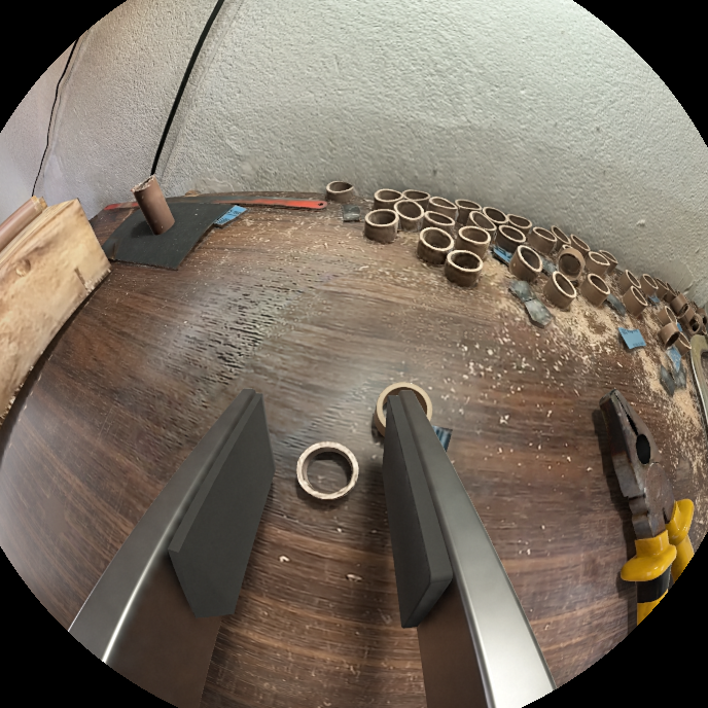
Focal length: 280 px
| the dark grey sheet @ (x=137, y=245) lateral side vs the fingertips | Left. |
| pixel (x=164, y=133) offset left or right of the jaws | Left by 152 millimeters. |
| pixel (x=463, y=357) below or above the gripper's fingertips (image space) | Above. |
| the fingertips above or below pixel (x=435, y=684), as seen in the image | Above. |
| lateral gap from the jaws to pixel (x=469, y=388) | Right by 58 millimeters. |
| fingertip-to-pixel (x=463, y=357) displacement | Right by 58 millimeters, then up by 7 millimeters, then forward by 46 millimeters. |
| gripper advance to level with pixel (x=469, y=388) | 34 millimeters. |
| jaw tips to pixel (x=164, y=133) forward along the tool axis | 134 millimeters. |
